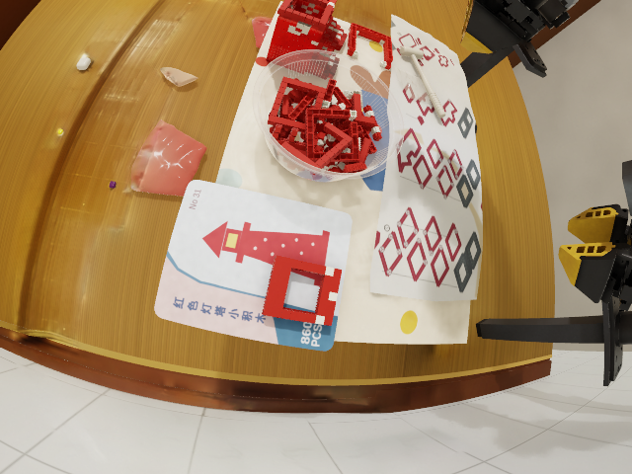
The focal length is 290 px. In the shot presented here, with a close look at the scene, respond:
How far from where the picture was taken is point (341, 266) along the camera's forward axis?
0.311 meters

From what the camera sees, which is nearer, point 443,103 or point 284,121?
point 284,121

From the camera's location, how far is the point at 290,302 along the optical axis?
288 millimetres

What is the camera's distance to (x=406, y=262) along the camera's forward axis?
0.337 m

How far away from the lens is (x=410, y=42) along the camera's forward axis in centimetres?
44.0

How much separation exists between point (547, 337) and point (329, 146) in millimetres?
593

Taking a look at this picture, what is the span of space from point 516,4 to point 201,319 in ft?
1.352

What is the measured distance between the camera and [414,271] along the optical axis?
13.33 inches

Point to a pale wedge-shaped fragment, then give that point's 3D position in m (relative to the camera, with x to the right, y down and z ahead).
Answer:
(174, 77), at (-0.325, -0.365, 0.546)

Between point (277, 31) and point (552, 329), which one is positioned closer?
point (277, 31)

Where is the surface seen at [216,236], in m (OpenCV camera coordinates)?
(-0.099, 0.000, 0.279)

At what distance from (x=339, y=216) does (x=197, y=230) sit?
15.3 centimetres

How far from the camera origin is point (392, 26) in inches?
17.30

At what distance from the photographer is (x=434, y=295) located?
0.341m

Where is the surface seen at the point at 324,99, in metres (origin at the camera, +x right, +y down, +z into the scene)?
(0.010, -0.159, 0.313)

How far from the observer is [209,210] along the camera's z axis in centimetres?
28.2

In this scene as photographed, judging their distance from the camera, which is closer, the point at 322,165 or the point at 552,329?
the point at 322,165

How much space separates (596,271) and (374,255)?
0.792 feet
